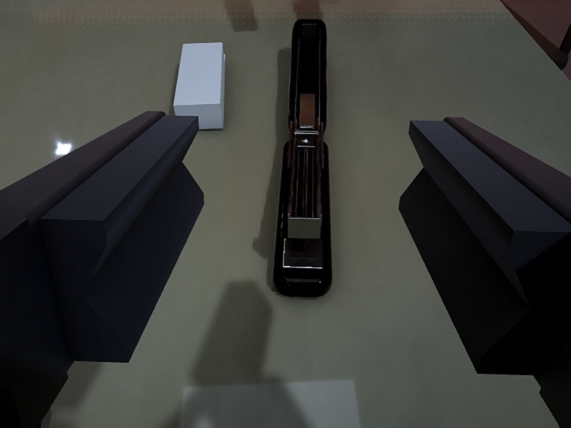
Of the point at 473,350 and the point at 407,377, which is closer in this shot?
the point at 473,350

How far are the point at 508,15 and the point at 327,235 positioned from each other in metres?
0.34

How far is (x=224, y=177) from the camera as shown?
0.881 feet

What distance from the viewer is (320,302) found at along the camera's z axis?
21.0 centimetres

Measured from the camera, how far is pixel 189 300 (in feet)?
0.69

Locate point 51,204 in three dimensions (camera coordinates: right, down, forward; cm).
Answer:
(-2.9, -0.1, 5.5)

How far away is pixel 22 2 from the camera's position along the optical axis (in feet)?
1.44

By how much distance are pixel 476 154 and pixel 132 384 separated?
0.537ft

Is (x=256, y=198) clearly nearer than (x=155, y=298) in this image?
No

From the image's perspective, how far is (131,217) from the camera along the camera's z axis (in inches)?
2.49

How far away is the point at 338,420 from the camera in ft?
0.57

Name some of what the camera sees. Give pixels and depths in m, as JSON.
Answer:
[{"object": "black stapler", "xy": [306, 267], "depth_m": 0.209}, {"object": "white box", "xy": [208, 101], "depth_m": 0.285}]

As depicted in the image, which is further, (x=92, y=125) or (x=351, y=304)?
(x=92, y=125)

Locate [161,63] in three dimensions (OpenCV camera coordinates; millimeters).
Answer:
(-99, -120, 359)

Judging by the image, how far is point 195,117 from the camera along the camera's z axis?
9.9 centimetres

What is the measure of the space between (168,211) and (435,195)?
0.177ft

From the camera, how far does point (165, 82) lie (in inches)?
13.38

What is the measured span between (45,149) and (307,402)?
225 mm
